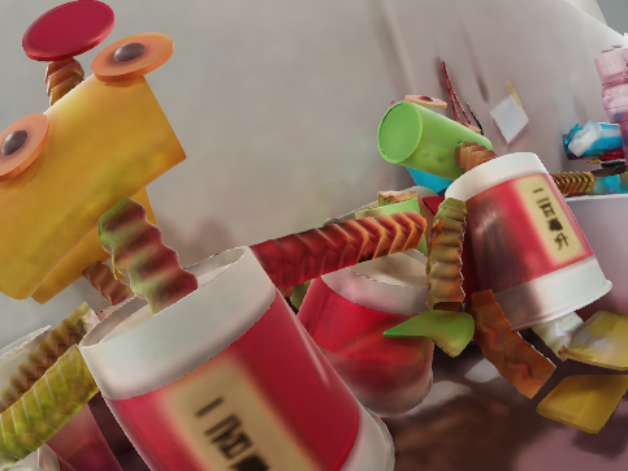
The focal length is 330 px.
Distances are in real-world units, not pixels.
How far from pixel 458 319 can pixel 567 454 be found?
0.08 m

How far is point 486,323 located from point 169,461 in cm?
11.2

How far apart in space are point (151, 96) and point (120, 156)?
1.6cm

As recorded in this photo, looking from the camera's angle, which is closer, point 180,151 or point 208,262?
point 180,151

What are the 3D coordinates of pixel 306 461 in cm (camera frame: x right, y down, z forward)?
(-0.3, 5.0, 6.3)

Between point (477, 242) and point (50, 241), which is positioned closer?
point (50, 241)

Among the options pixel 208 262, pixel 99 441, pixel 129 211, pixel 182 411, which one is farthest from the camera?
pixel 99 441

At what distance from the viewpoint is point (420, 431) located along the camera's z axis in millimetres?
143

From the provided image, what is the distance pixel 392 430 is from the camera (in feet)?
0.50

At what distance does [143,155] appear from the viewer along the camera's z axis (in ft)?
0.24

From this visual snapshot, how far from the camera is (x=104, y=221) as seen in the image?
7.4 centimetres

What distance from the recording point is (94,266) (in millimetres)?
146

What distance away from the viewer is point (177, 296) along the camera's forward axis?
0.08 m

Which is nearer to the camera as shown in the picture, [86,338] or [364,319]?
[86,338]

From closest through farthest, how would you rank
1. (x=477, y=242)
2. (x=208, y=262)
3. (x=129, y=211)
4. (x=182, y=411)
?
(x=182, y=411), (x=129, y=211), (x=208, y=262), (x=477, y=242)

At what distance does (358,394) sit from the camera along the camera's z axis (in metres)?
0.12

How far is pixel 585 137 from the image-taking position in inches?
14.72

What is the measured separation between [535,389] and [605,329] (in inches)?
1.99

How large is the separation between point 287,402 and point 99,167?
69 mm

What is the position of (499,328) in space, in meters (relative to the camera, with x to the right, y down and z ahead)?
(0.068, 0.034, 0.105)

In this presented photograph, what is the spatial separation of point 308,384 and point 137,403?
39 mm

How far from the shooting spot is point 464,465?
110mm

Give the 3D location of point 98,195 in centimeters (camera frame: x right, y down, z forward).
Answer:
(-5.4, -1.0, 7.1)
